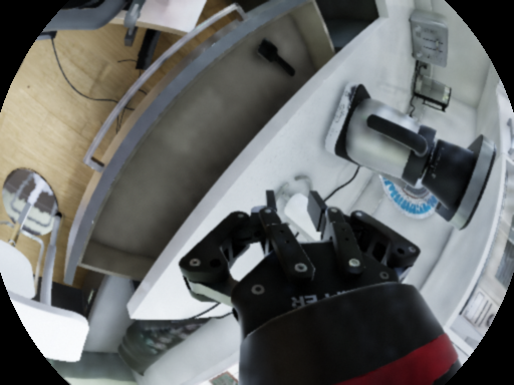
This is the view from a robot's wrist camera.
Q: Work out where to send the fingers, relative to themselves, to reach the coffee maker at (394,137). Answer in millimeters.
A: right by 190; up by 62; forward by 94
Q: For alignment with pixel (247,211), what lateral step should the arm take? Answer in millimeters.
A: left by 48
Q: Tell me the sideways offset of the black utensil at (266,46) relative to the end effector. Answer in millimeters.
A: left by 9
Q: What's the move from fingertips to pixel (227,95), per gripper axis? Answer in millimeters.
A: left by 94; up by 122; forward by 257
